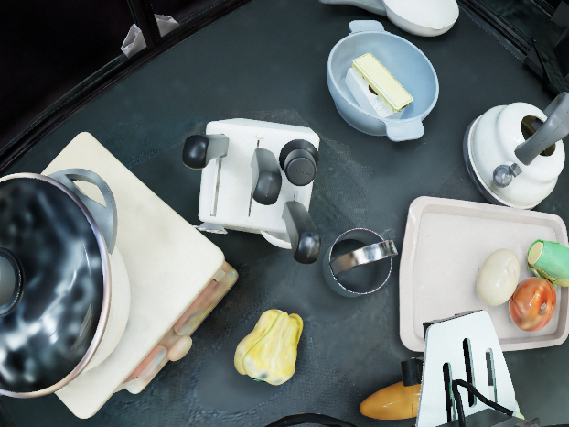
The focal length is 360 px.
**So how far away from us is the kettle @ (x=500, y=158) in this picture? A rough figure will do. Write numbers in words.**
Thirty-two centimetres.

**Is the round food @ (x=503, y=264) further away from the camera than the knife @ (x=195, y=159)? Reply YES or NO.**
YES.

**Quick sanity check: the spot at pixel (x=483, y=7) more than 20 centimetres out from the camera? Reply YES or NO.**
YES.

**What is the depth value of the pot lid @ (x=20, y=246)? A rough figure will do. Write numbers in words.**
Fourteen centimetres.

